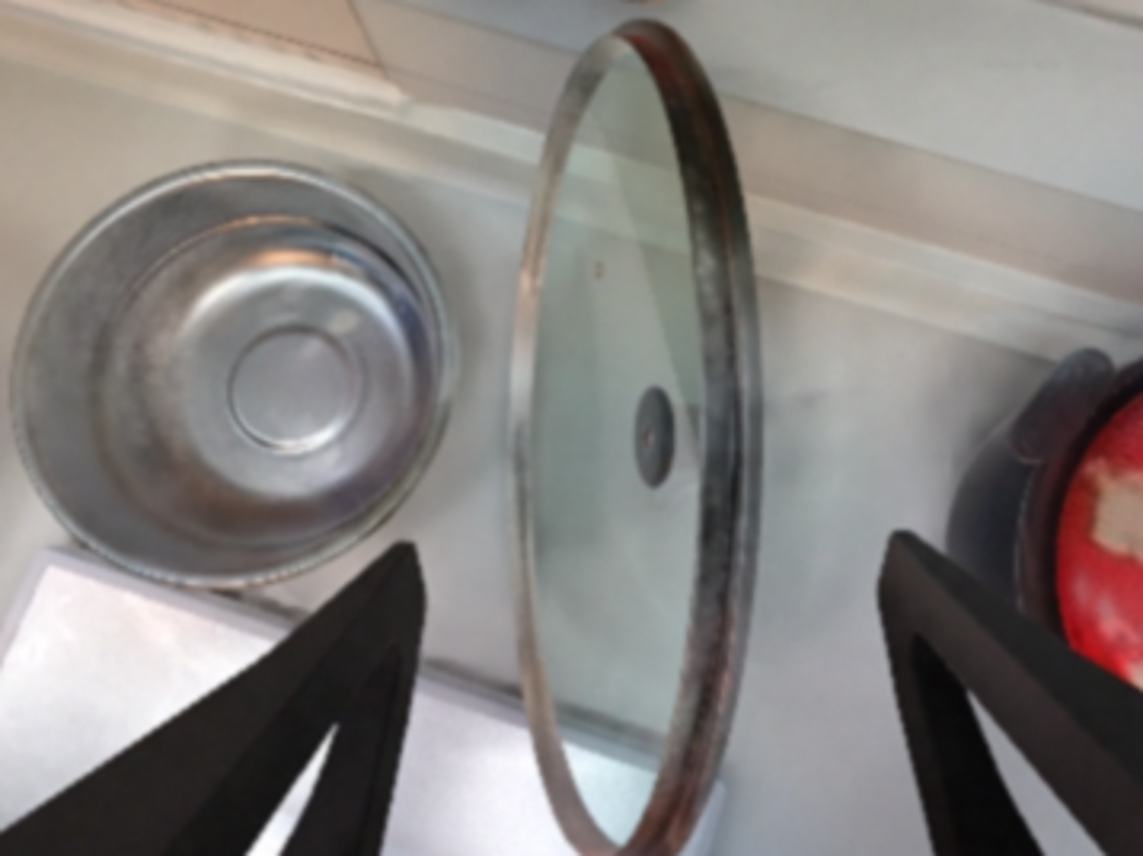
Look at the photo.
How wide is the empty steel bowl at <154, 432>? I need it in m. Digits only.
0.228
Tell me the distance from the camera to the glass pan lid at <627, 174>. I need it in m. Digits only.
0.327
